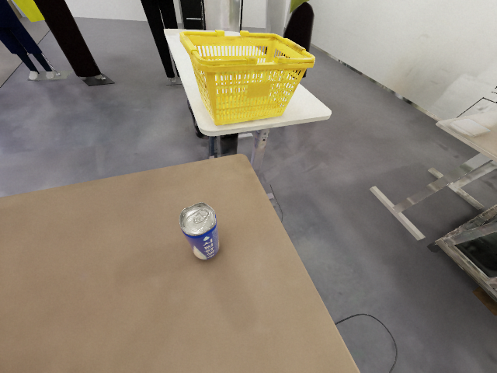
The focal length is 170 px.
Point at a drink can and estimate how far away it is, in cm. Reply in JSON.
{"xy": [204, 231], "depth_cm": 22.6}
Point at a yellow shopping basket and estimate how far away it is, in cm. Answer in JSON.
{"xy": [252, 99], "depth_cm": 52.6}
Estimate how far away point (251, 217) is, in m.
0.393
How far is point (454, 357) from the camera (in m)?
0.974
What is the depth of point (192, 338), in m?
0.260
